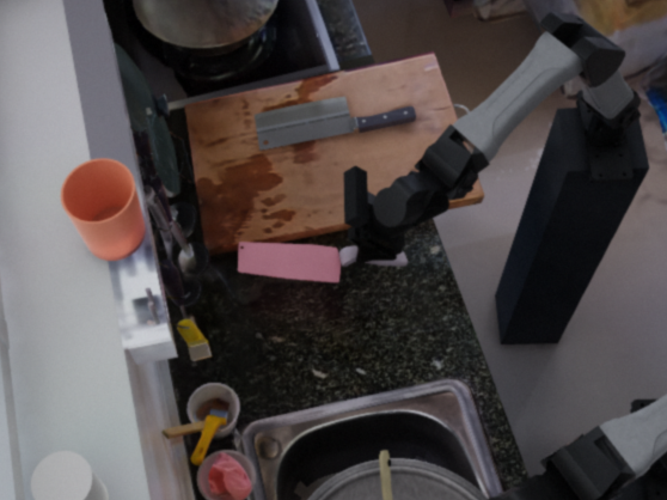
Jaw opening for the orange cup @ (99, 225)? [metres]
around 0.09 meters
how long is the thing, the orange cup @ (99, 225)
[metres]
around 0.14 meters
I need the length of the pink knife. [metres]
around 0.19 meters
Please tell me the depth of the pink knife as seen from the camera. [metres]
around 1.57 meters
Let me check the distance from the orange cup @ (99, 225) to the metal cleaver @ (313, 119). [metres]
around 0.73 meters
